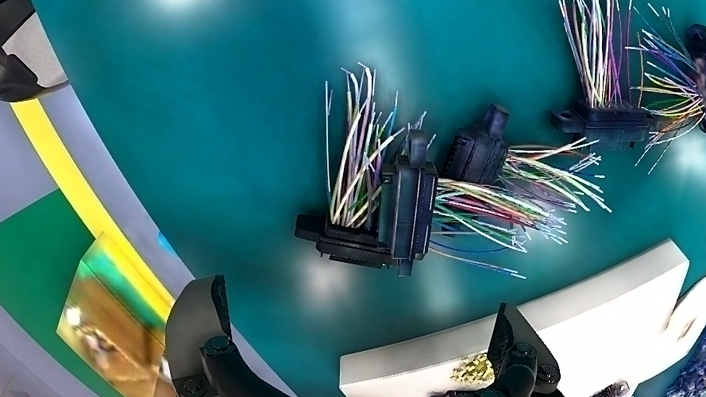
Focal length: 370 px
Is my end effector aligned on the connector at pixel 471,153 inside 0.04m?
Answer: No
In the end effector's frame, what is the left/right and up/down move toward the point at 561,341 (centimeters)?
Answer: It's 20.9cm right and 11.8cm down.
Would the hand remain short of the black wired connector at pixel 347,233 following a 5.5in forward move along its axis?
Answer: No
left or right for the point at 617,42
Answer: Right for the point at 617,42.
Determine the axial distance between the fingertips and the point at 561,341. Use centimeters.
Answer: Roughly 10.0cm ahead of the tips.
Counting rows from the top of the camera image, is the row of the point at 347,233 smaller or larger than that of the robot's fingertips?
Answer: The row number is smaller for the point at 347,233.
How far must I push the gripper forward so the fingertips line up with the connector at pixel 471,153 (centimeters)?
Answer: 6.4cm more.
